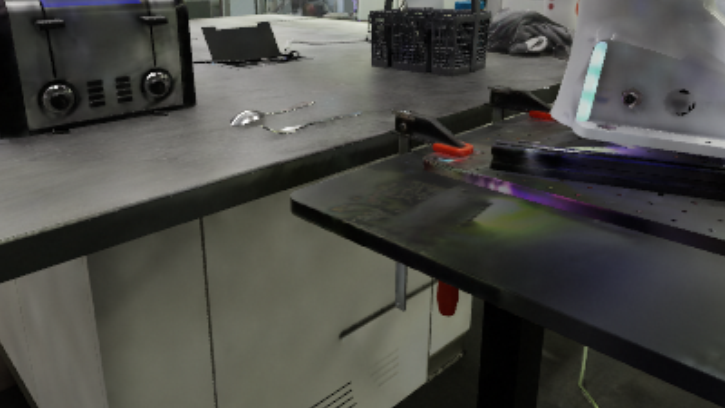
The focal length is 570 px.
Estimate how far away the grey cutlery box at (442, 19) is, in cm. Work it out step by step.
Physical size ≈ 25.3 cm
Opposite edges: (368, 19), (488, 19)
Size in the image = 488 - 368 = 120 px
Depth = focal length * physical size / size in the image = 570 * 25.3 / 120 = 120.2 cm
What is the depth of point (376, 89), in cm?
103.2
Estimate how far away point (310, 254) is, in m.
1.228
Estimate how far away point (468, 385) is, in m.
1.672
